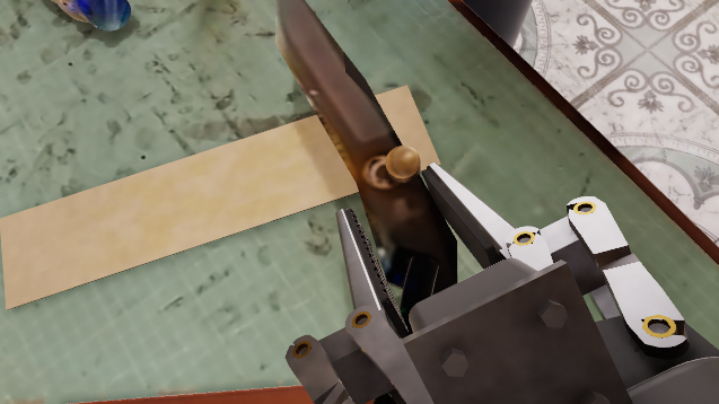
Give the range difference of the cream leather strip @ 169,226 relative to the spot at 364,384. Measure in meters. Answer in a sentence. The cream leather strip @ 169,226 is 0.167 m farther back.
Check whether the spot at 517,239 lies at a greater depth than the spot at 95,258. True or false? False.
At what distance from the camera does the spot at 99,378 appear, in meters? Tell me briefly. Estimated at 0.280 m.
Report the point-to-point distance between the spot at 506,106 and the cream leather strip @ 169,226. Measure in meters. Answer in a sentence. I'd say 0.243 m.
